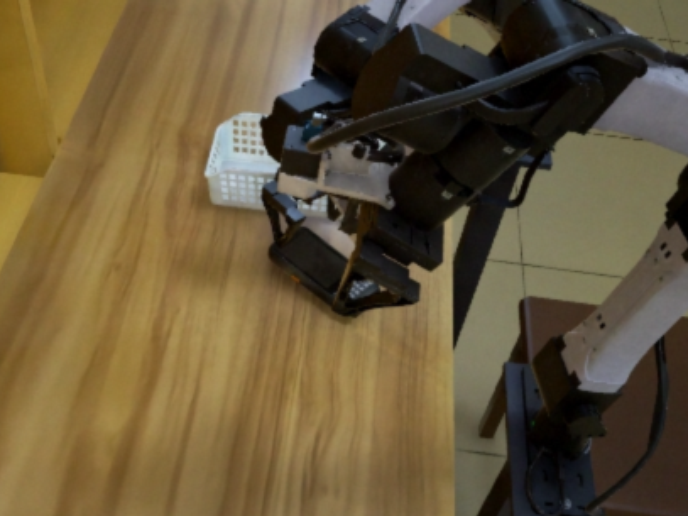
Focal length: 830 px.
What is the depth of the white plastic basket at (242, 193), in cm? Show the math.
Actual span ≈ 14.0 cm
Edges: (233, 206), (256, 113)
Span in the image = √((256 − 233)² + (206 − 113)²) = 96 px
Distance from the camera = focal length × actual span / span in the image = 830 × 14.0 / 96 = 121.0 cm
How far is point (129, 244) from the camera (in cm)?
112.8
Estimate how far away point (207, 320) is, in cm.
105.3
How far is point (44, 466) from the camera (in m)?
0.909
